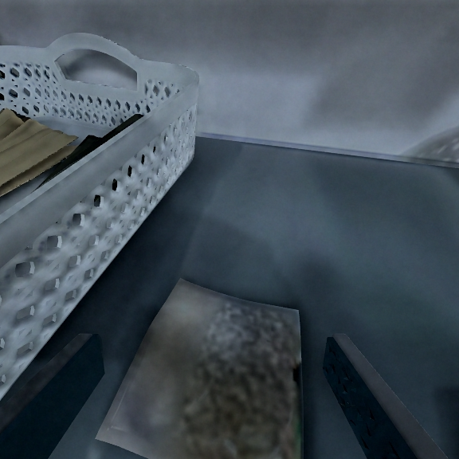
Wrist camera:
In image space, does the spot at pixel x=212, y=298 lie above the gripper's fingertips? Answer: Yes.
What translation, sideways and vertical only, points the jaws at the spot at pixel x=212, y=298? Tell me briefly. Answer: 2 millimetres left and 8 millimetres up in the gripper's frame.
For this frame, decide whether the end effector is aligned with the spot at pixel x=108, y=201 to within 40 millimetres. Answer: no
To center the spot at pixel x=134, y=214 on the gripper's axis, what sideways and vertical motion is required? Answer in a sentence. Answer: In the tool frame, pointing the fingers straight at the spot at pixel x=134, y=214 calls for a shift of 55 millimetres left and 52 millimetres up.
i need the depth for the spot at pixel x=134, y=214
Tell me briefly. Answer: Estimated at 127 millimetres.
